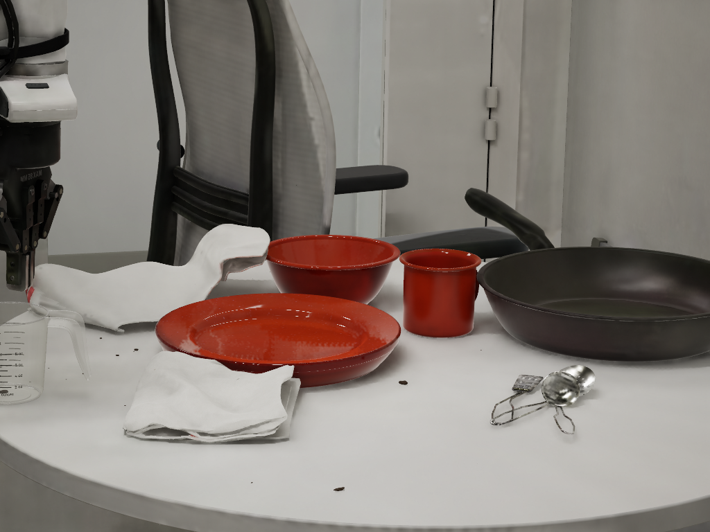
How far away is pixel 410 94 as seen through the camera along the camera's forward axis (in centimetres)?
333.4

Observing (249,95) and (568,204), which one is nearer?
(249,95)

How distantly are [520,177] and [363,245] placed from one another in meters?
1.072

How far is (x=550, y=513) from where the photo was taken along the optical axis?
5.647 feet

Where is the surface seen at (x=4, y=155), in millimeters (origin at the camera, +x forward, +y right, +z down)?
(1872, -329, -104)

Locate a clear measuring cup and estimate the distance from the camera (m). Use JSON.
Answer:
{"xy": [30, 327], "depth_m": 1.946}

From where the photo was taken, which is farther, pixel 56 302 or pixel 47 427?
pixel 56 302

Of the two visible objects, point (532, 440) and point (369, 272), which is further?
point (369, 272)

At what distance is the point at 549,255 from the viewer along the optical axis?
7.826 feet

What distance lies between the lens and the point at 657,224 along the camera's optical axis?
3.086 m

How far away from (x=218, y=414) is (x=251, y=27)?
3.215 ft

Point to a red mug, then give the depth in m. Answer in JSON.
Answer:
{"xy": [450, 274], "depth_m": 2.202}

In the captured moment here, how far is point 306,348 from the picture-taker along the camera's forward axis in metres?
2.119

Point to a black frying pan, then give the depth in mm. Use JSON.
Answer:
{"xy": [542, 282], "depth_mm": 2372}

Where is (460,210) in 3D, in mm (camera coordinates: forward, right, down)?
(3410, 181, -95)

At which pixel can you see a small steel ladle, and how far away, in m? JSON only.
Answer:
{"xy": [557, 390], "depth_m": 2.012}

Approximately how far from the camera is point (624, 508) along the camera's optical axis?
5.701 ft

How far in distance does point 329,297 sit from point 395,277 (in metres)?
0.237

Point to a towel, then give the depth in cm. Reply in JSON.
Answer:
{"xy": [195, 395], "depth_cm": 192.1}

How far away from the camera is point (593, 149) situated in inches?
130.89

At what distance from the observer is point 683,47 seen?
2.964m

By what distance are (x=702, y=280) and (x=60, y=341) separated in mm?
751
